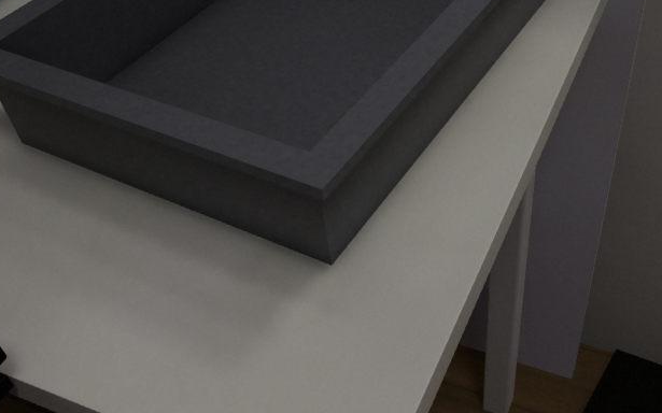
Quick one: depth of the tub at pixel (x=258, y=27) in cm? Roughly is fine.
Relative to the camera, the tub at pixel (x=258, y=27) sits at a depth of 65 cm.
Give the depth of the point at (x=342, y=212) relative to the camera. I need it in cm. Roughly is fine.
From the lens, the point at (x=342, y=212) is about 44 cm away.
Figure out whether the point at (x=166, y=10) or the point at (x=189, y=255) is nearer the camera.
Of the point at (x=189, y=255) and the point at (x=166, y=10), the lower depth value goes to the point at (x=189, y=255).
